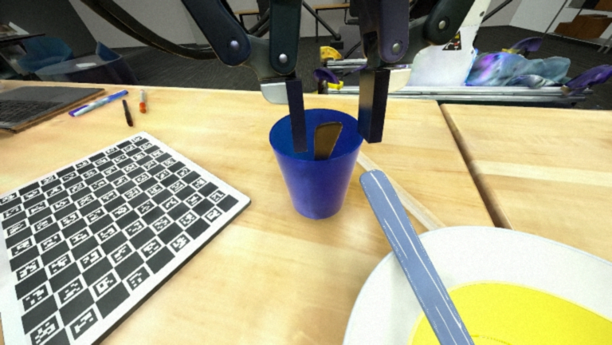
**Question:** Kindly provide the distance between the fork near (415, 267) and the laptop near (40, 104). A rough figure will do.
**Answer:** Looks like 84 cm.

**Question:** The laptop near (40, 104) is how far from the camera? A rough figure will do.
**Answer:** Its depth is about 48 cm.

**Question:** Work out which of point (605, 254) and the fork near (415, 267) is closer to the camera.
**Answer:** The fork near (415, 267) is closer.

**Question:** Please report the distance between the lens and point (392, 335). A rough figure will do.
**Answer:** Maybe 11 cm.

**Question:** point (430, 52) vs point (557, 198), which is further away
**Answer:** Point (430, 52) is the more distant one.

